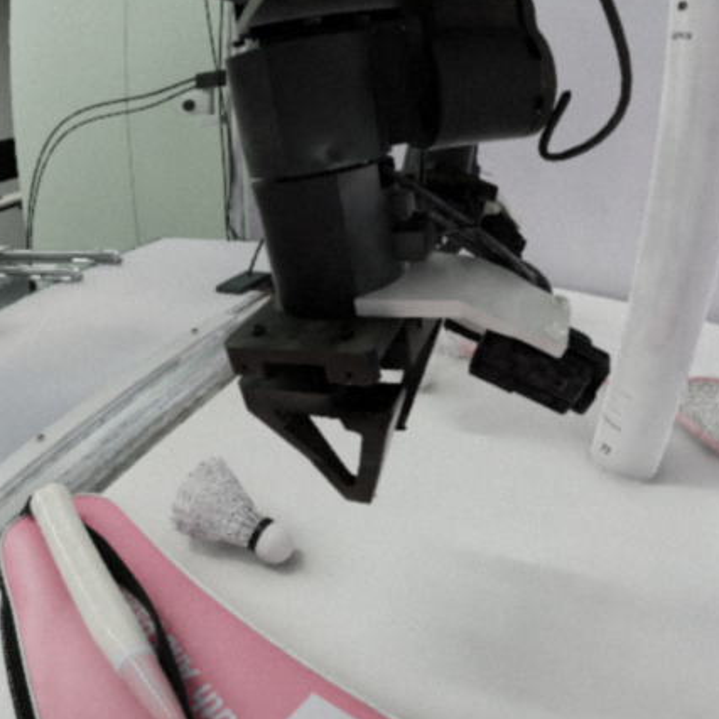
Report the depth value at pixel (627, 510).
36.9 centimeters
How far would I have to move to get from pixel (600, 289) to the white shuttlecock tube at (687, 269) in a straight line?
57.3 centimeters
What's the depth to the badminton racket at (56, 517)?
28.6 centimeters
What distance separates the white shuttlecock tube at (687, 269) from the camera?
32.1 centimeters
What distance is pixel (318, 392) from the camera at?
20.0 centimeters
